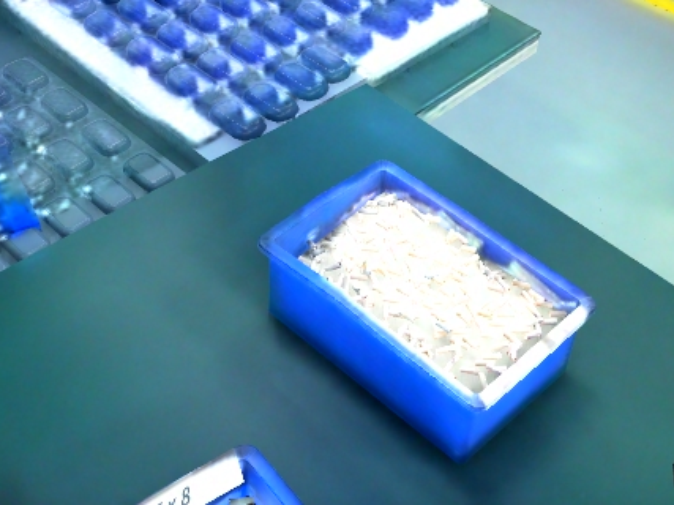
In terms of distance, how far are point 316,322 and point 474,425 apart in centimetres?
11.5

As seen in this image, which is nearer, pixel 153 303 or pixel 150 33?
pixel 153 303

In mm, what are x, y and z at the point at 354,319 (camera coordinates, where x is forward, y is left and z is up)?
(575, -9, -36)

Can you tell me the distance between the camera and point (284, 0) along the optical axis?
3.113 feet

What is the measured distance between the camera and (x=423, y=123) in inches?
31.13

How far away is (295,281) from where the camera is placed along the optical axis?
611 mm

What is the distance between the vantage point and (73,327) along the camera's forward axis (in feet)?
2.098

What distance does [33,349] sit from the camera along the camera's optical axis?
2.055 feet

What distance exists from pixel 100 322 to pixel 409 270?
0.628 ft

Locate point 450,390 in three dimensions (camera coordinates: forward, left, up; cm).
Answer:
(53.9, -5.8, -7.0)

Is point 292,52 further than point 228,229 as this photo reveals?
Yes

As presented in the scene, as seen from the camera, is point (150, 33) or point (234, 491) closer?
point (234, 491)

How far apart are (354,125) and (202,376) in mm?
255

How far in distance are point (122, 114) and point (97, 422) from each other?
345mm

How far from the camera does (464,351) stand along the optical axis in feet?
1.912

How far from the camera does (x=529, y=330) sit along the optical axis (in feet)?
1.923

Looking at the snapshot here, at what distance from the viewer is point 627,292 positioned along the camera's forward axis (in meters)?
0.675

